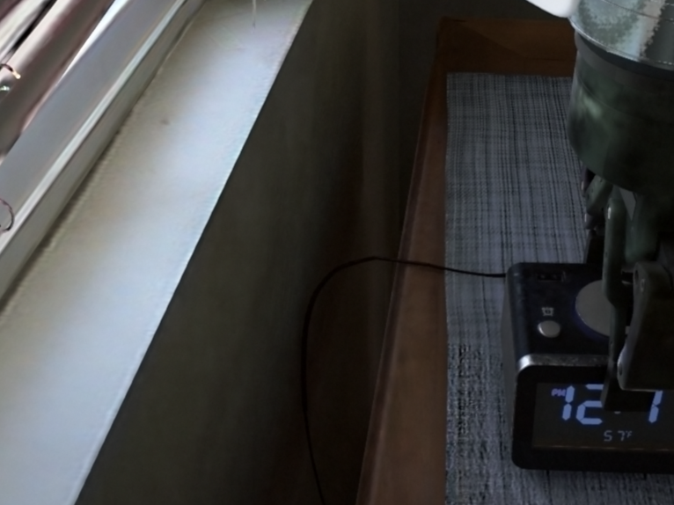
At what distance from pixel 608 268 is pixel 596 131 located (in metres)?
0.06

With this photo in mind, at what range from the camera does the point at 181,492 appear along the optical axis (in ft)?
1.31

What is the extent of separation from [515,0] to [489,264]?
0.62m

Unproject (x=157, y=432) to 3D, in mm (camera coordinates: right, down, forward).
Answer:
(-75, 75, 362)

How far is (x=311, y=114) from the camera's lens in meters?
0.61

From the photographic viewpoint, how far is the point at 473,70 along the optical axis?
0.73 m

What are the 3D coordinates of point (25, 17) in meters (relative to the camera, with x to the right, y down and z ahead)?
(-0.105, -0.080, 0.290)

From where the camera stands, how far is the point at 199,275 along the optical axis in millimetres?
399

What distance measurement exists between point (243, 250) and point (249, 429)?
4.55 inches

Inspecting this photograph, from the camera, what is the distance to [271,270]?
53.4 cm

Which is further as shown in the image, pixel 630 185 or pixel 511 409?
pixel 511 409

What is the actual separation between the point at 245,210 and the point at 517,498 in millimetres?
204

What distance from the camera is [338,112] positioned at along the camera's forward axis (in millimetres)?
719

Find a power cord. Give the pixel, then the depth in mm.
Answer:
(304,393), 652 mm

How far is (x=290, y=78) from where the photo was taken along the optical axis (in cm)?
54.3

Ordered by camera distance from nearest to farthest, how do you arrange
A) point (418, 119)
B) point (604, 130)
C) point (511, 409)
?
point (604, 130) < point (511, 409) < point (418, 119)

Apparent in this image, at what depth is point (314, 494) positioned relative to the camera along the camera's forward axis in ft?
2.47
